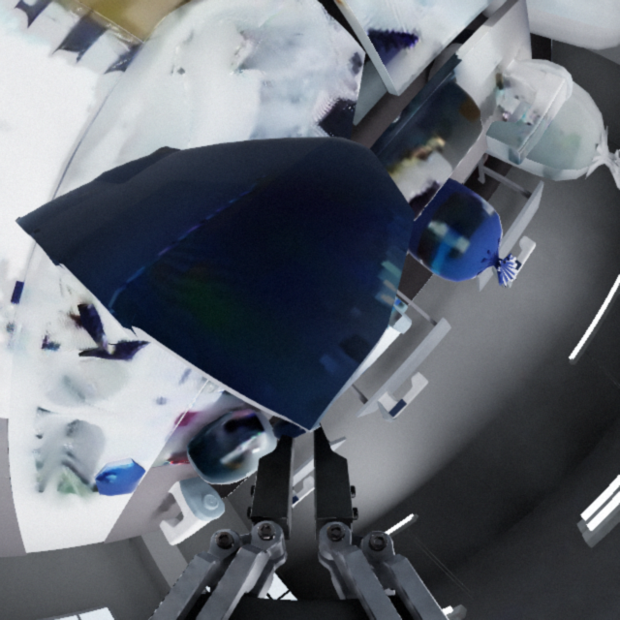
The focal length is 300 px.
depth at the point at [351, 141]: 23 centimeters
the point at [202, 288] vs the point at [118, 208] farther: The point at [118, 208]
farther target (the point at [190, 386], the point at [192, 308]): The point at [190, 386]
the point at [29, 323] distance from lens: 38 centimeters
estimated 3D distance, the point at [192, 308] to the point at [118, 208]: 15 centimeters
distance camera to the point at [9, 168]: 23 centimeters
